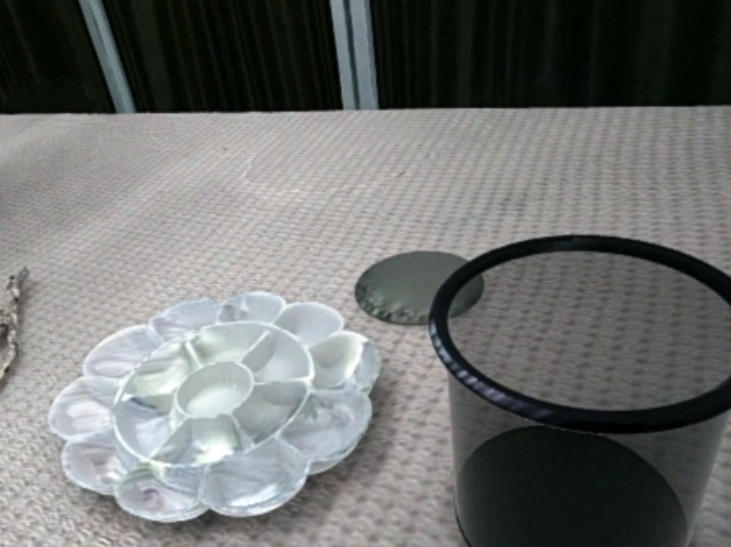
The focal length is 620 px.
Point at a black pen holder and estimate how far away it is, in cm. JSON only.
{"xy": [534, 353], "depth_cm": 24.5}
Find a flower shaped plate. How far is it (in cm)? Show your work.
Position in the image: (165, 395)
Endpoints: (47, 418), (367, 396)
Size in the image = sqrt((367 - 47)^2 + (418 - 396)^2) = 321 px
Real size ≈ 16.4 cm
Distance from the camera = focal length * real size / size in the image = 620 * 16.4 / 321 = 31.7 cm
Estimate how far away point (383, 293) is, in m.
0.38
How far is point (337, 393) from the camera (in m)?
0.29
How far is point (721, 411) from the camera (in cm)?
14.7
